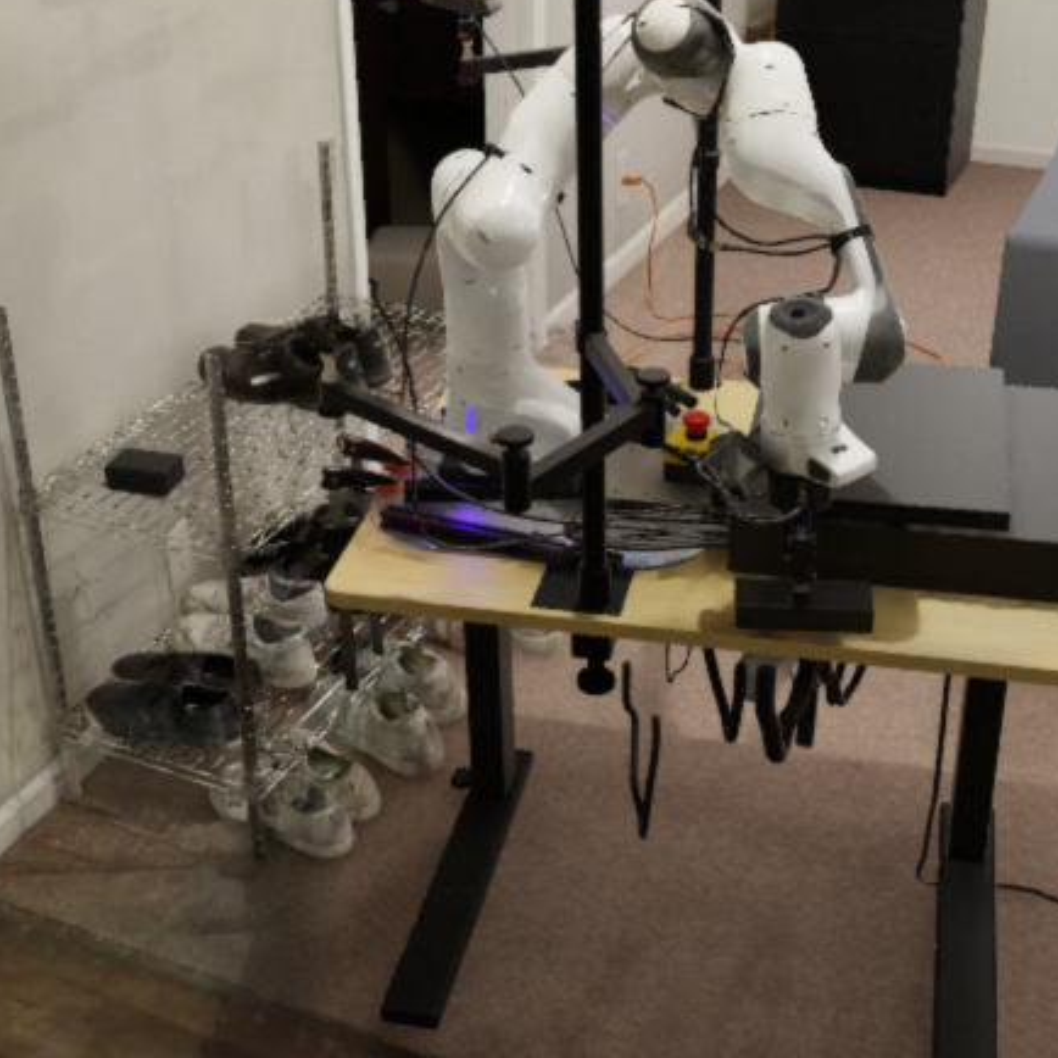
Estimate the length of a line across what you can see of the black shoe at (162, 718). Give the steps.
True size ~ 9.5 cm
Edge pixels: (159, 740), (168, 682)
Size in the image = sqrt((168 - 159)**2 + (740 - 682)**2) = 59 px
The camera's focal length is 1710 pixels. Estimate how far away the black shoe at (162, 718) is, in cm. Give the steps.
Distance from the camera = focal length * true size / size in the image = 1710 * 9.5 / 59 = 275.3 cm
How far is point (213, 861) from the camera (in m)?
2.75
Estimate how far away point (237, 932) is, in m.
2.60
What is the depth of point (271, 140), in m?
3.14
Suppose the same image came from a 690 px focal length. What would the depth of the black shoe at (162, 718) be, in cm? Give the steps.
Distance from the camera = focal length * true size / size in the image = 690 * 9.5 / 59 = 111.1 cm
